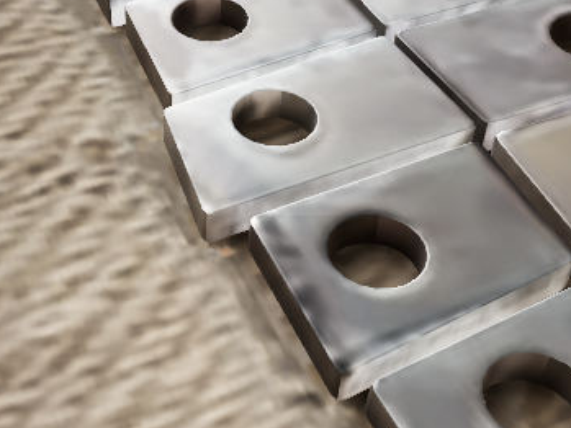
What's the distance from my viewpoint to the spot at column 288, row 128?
approximately 147 millimetres

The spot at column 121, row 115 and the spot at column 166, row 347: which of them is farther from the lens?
the spot at column 121, row 115

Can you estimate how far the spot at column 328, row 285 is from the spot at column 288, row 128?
approximately 34 millimetres

